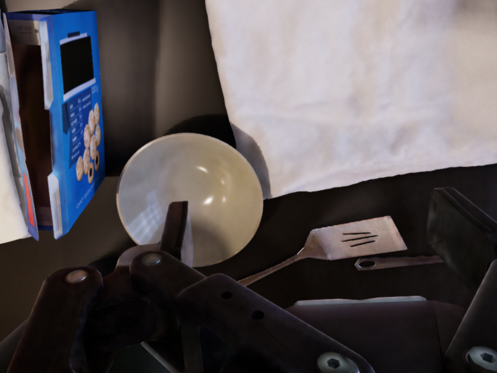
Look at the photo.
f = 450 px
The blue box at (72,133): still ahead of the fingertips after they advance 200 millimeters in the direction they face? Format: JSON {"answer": true}
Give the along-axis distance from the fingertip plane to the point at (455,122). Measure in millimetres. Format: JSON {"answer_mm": 325}
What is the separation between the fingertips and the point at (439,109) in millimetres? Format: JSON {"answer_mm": 398}
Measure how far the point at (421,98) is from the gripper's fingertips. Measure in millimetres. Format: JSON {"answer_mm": 387}
